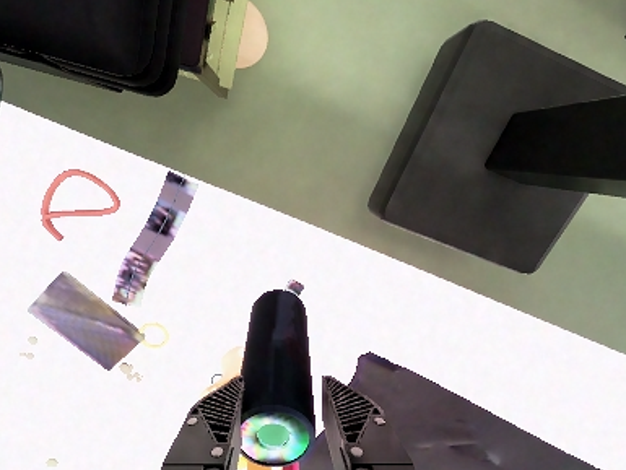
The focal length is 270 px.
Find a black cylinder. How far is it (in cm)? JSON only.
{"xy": [280, 402], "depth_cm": 14.1}
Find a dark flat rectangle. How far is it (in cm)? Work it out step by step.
Pixel: (54, 304)
Opposite edges: (44, 289), (126, 355)
Apparent size = √((126 − 44)² + (355 − 289)²) = 105 px
True size ≈ 14.1 cm
Distance from the camera = focal length × true size / apparent size = 270 × 14.1 / 105 = 36.3 cm
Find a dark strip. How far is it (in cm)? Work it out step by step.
Pixel: (137, 277)
Opposite edges: (139, 233), (169, 247)
Apparent size = √((169 − 139)² + (247 − 233)²) = 33 px
True size ≈ 4.1 cm
Distance from the camera = focal length × true size / apparent size = 270 × 4.1 / 33 = 33.5 cm
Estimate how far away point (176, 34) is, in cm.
57.0
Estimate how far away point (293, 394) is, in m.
0.148
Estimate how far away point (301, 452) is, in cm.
14.9
